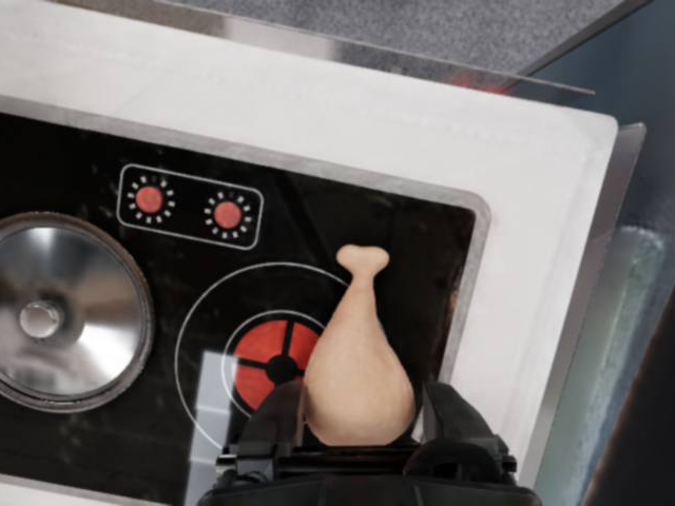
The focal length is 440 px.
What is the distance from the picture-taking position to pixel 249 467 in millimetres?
143

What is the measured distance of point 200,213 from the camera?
0.694 feet

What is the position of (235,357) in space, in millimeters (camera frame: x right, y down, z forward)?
(-50, 52, 222)

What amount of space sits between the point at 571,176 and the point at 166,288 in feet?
0.659

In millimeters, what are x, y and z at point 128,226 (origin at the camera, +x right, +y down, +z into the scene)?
(-99, -13, 214)

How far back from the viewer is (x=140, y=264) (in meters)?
0.217

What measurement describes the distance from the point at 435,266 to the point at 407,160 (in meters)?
0.052

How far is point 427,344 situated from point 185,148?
0.486 ft

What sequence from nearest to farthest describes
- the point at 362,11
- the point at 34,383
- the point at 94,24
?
1. the point at 94,24
2. the point at 34,383
3. the point at 362,11

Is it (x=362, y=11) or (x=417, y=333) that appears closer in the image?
(x=417, y=333)

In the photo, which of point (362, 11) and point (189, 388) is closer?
point (189, 388)

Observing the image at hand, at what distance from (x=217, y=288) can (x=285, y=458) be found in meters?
0.094

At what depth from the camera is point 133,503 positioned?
0.776ft

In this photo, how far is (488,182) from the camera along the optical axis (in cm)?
20.9

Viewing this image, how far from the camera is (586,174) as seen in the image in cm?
20.6

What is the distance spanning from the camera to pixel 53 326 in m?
0.209

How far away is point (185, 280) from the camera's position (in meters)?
0.217
